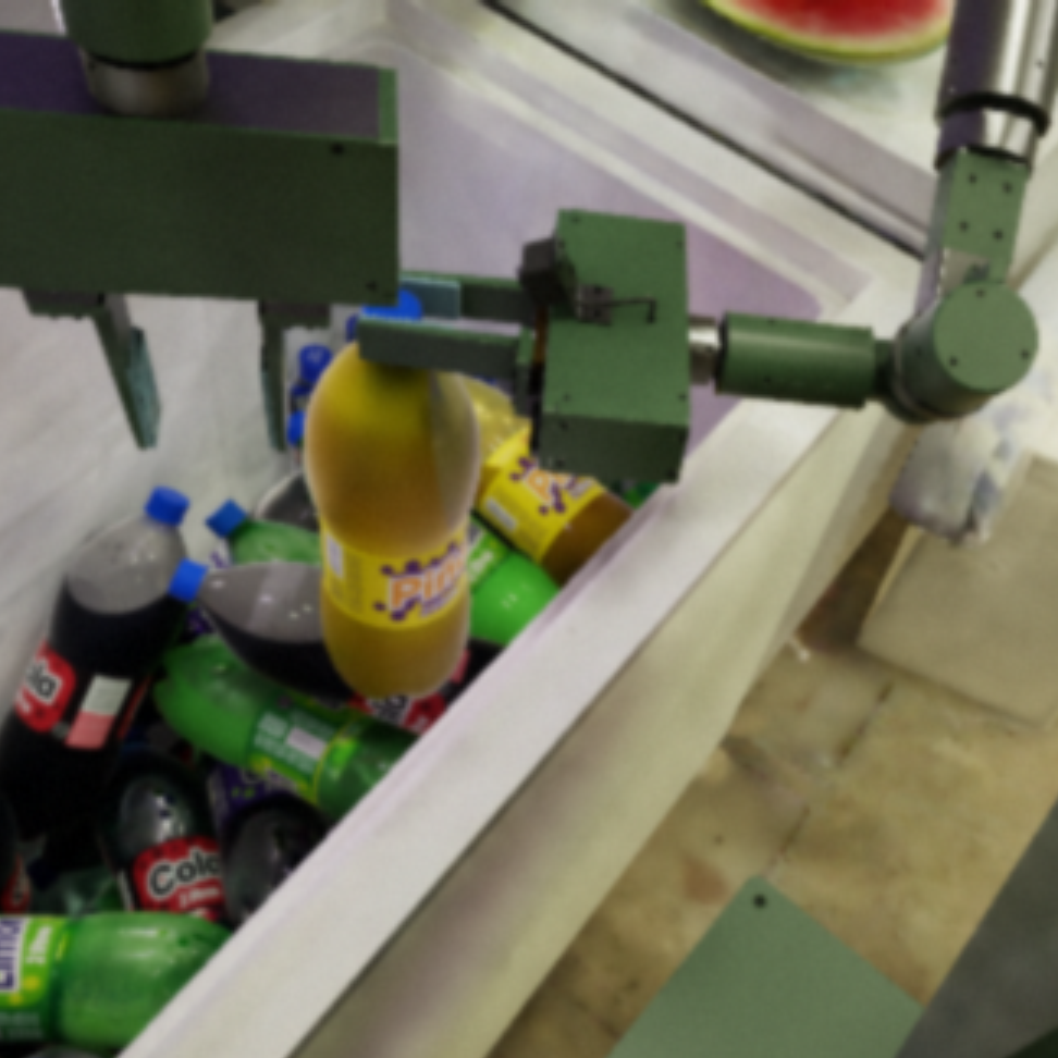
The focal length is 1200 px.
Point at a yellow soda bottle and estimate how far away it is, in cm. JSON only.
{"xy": [390, 631], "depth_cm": 76.0}
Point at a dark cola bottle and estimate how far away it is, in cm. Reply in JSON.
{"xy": [99, 638], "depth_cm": 95.3}
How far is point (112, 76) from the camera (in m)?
0.36
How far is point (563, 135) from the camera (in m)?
0.91
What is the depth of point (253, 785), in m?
1.03
